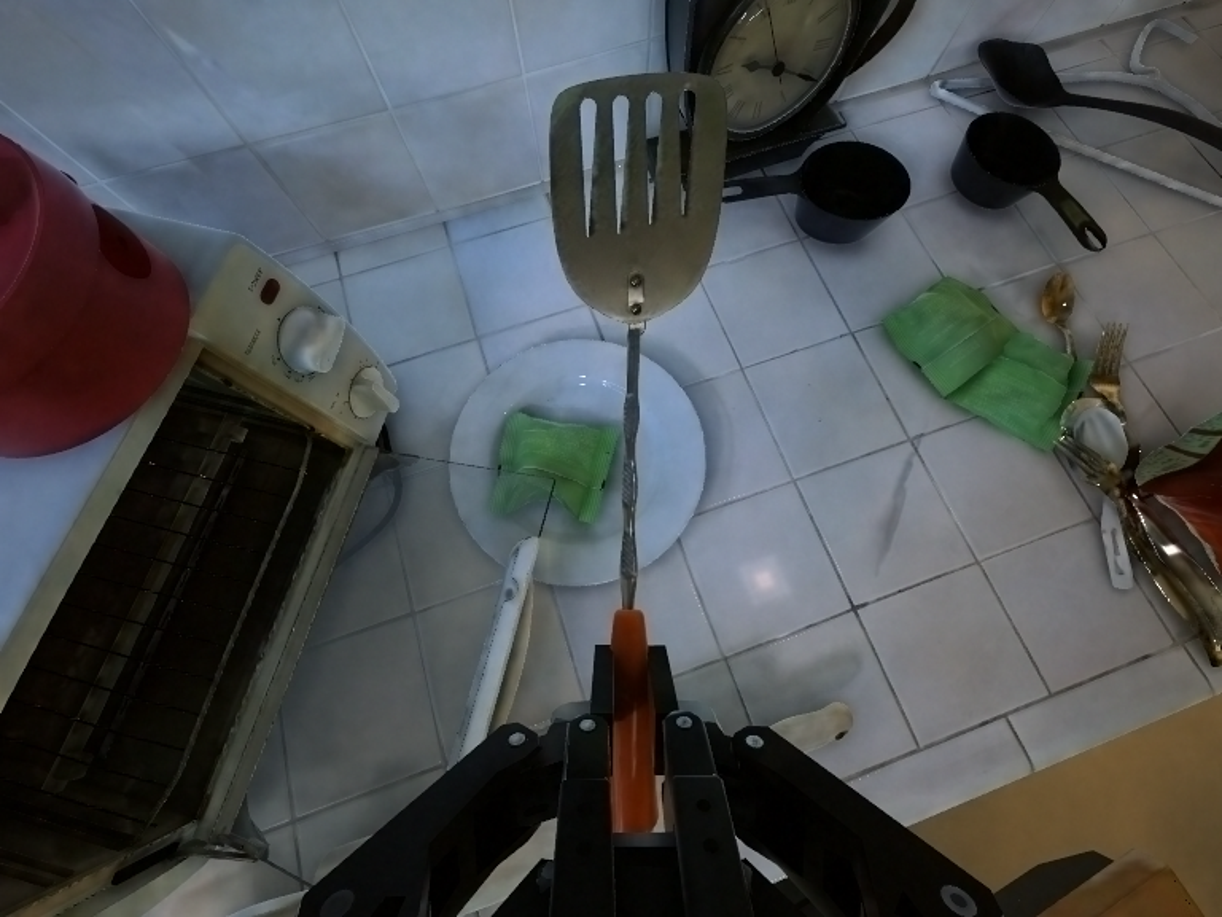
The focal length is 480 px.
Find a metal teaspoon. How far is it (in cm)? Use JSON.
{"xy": [1058, 304], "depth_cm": 45.3}
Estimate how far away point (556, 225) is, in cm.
19.9
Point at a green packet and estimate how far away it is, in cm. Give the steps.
Position in the image: (1027, 381)
Edge pixels: (997, 425), (1039, 340)
Size in pixels = sqrt((1039 - 997)^2 + (425 - 340)^2) = 95 px
True size ≈ 7.9 cm
Distance from the camera = focal length * true size / size in pixels = 480 * 7.9 / 95 = 39.9 cm
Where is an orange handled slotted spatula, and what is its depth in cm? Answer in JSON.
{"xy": [638, 277], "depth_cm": 20.0}
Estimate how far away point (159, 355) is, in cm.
21.5
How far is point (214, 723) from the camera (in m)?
0.335
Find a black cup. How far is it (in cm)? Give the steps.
Position in the image: (858, 190)
Edge pixels: (805, 159), (836, 244)
Size in pixels = sqrt((836 - 805)^2 + (244 - 159)^2) = 90 px
True size ≈ 8.3 cm
Distance from the camera = focal length * true size / size in pixels = 480 * 8.3 / 90 = 44.3 cm
